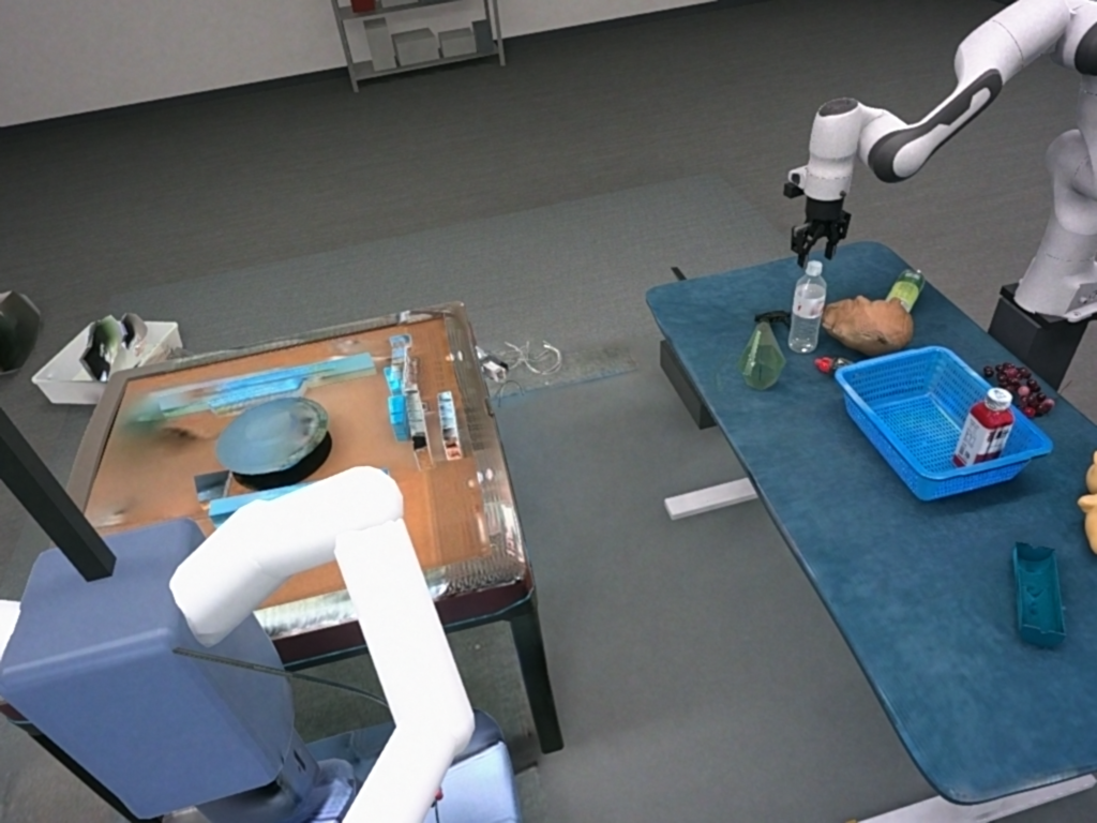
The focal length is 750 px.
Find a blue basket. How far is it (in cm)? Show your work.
Position in the image: (935, 359)
Edge pixels: (886, 459), (982, 379)
Span in the image = √((982 − 886)² + (459 − 379)²) = 125 px
Real span ≈ 26.1 cm
Distance = focal length × real span / span in the image = 750 × 26.1 / 125 = 156.6 cm
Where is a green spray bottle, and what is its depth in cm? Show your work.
Position in the image: (765, 365)
Edge pixels: (745, 347), (783, 367)
Span in the image = √((783 − 745)² + (367 − 347)²) = 43 px
Real span ≈ 9.4 cm
Distance = focal length × real span / span in the image = 750 × 9.4 / 43 = 164.0 cm
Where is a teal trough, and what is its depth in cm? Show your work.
Position in the image: (1041, 618)
Edge pixels: (1016, 596), (1059, 590)
Span in the image = √((1059 − 1016)² + (596 − 590)²) = 43 px
Real span ≈ 7.1 cm
Distance = focal length × real span / span in the image = 750 × 7.1 / 43 = 123.8 cm
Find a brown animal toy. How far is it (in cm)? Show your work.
Position in the image: (852, 322)
Edge pixels: (867, 299), (867, 354)
Span in the image = 354 − 299 = 55 px
Real span ≈ 12.6 cm
Distance = focal length × real span / span in the image = 750 × 12.6 / 55 = 171.8 cm
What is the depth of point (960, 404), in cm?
154.6
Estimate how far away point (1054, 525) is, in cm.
134.5
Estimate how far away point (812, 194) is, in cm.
152.1
